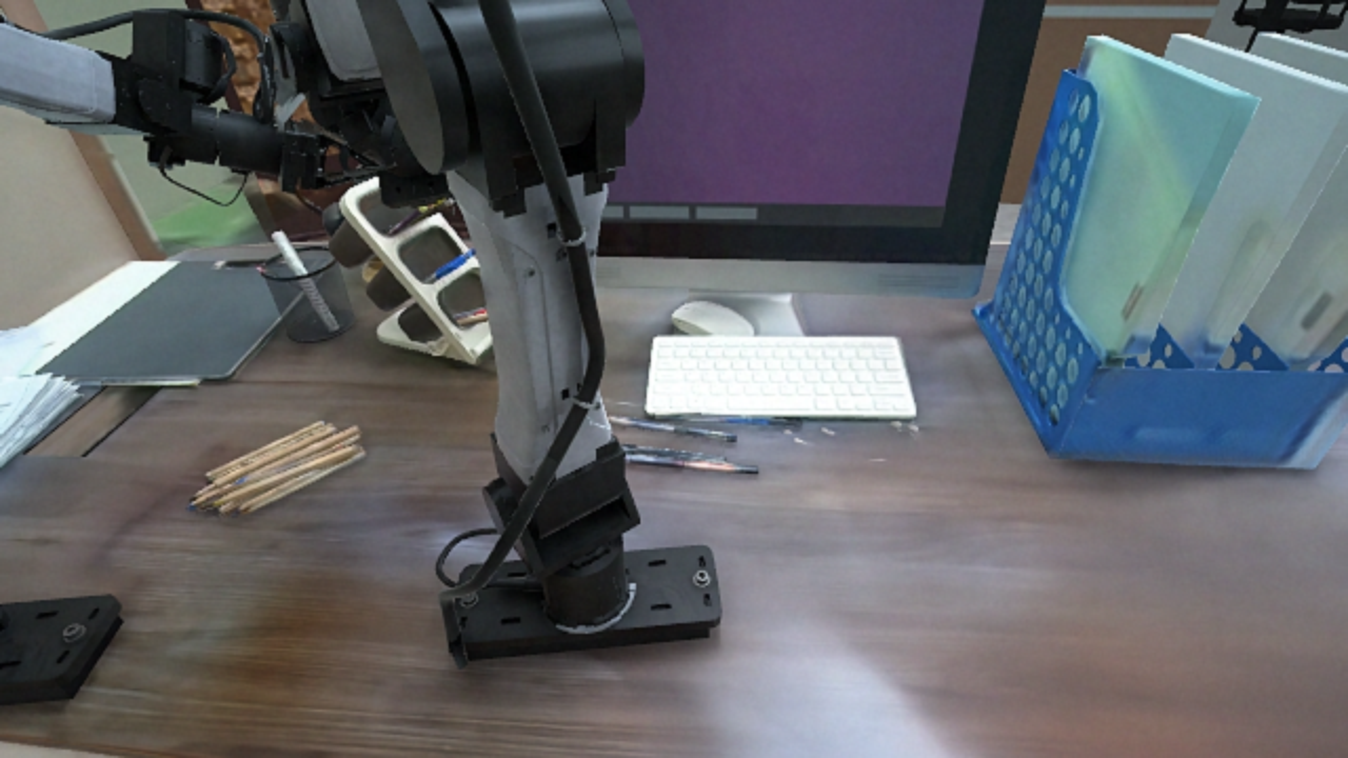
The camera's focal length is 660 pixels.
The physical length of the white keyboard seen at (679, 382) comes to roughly 11.4 in.
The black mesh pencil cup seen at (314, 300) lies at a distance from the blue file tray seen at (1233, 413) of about 38.8 in.
